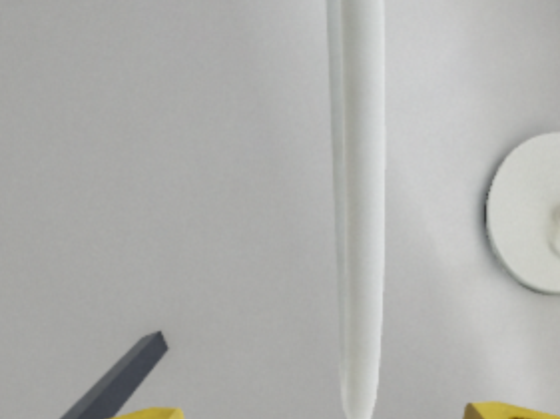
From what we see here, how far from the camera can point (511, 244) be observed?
1062 mm

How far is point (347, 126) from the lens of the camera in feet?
0.29

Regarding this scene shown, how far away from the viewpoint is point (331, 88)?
157 millimetres

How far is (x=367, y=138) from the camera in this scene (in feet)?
0.28

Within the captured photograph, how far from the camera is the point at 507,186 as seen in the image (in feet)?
3.46

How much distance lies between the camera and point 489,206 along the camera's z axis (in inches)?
41.94
